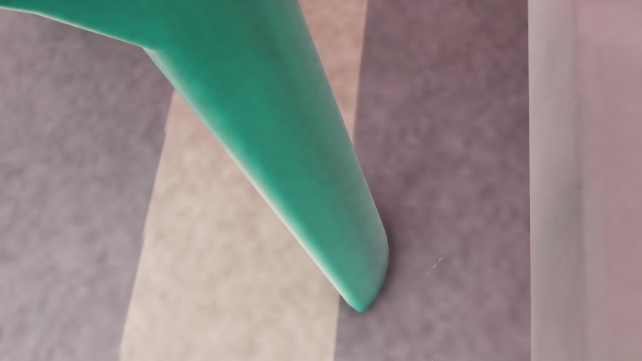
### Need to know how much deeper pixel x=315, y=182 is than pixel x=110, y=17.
I'd say 12.2 centimeters.

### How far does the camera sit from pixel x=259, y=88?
Approximately 18.7 centimeters.

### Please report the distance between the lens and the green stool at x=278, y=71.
Roughly 19.4 centimeters.

